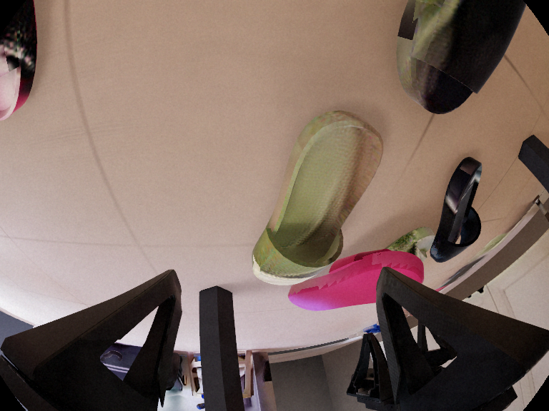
The z-distance from the camera to the black slipper at (454,207) is 21.3 cm.
Of point (449,246) and point (302,307), the shallower in depth is point (449,246).
The distance between the lens and point (233,404) is 22.2 cm.
From the lens, the green slipper at (310,246) is about 25.9 cm away.
As far as I can tell, point (119,313) is 5.0 cm from the camera.
In the depth comparison of point (422,233) and point (278,267), the closer one is point (278,267).
In this image, the depth of point (140,290) is roughly 6.7 cm.
